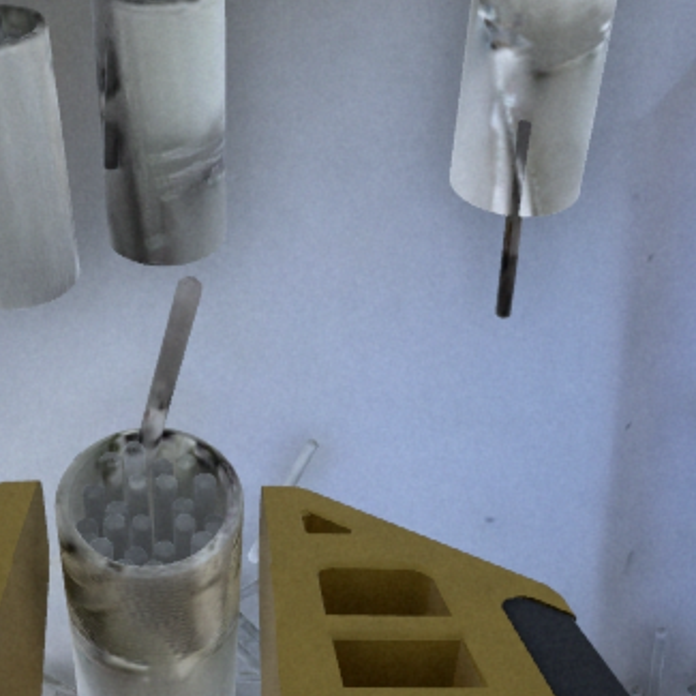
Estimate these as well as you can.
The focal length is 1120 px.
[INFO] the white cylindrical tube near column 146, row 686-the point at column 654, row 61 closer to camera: the white cylindrical tube near column 146, row 686
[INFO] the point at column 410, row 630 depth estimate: 3.8 inches
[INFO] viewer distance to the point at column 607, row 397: 8.9 inches
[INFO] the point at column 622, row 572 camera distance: 10.4 inches
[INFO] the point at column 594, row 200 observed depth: 7.9 inches
